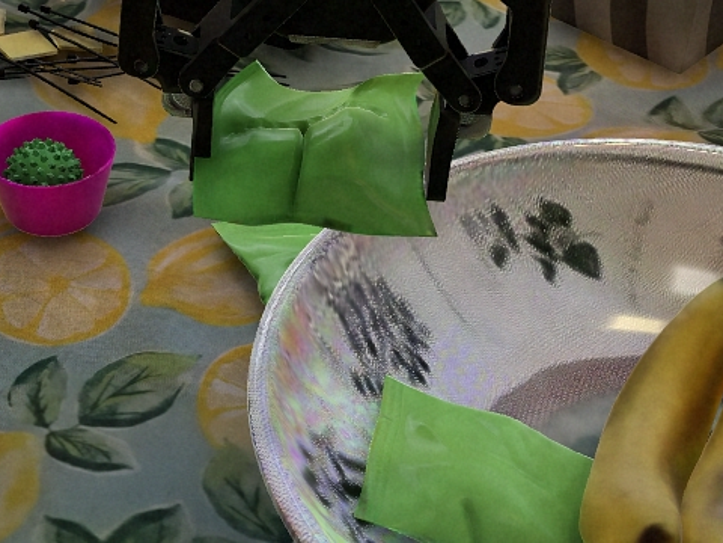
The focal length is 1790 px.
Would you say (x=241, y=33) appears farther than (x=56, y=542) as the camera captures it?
No

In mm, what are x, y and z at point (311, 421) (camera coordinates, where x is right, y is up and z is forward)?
(-18, -54, 644)

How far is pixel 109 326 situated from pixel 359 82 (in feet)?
0.758

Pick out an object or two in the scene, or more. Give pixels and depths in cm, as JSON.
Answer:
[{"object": "green pouch", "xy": [365, 172], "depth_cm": 63.0}]

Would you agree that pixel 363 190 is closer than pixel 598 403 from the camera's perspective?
Yes

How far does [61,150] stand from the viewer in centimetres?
78.9

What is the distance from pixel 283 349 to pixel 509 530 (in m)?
0.104

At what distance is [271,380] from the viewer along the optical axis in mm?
630

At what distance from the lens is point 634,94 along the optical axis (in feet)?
3.071

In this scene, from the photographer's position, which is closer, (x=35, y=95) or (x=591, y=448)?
(x=591, y=448)

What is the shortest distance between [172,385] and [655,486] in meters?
0.208

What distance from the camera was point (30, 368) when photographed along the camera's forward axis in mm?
725

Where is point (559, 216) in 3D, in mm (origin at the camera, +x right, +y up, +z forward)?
(84, 23, 762)

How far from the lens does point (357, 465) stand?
0.647 m

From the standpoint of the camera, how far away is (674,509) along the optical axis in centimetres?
60.3

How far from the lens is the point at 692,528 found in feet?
2.008

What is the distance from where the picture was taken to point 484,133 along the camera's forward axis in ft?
2.090

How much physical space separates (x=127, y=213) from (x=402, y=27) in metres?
0.248
